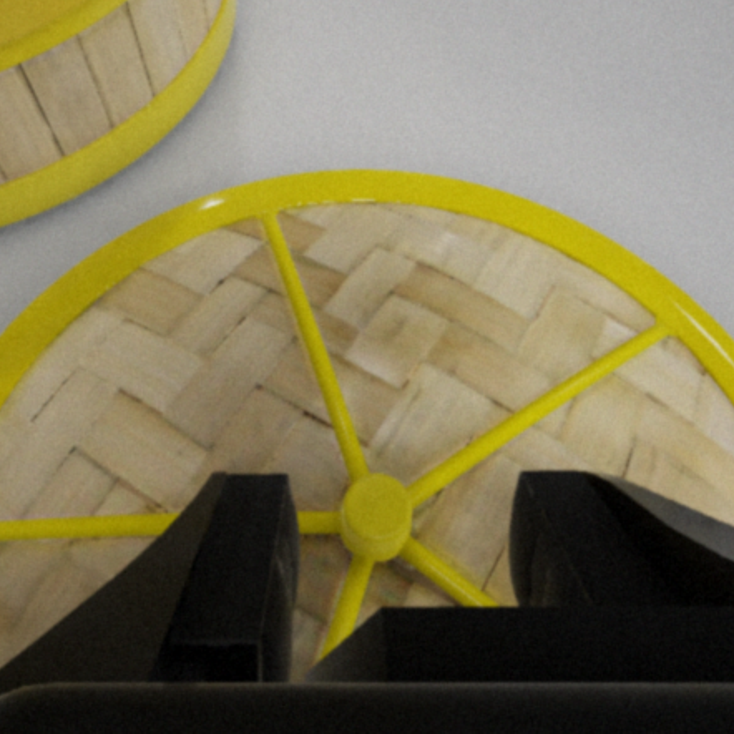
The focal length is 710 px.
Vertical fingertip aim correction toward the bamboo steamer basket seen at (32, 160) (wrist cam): up
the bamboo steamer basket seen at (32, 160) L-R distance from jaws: 3.9 in to the left
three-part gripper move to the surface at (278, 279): 1.0 in to the left, 1.2 in up, 2.8 in forward
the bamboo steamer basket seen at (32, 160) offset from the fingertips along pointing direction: 4.2 in
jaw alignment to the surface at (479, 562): 0.6 in to the right, 0.7 in down
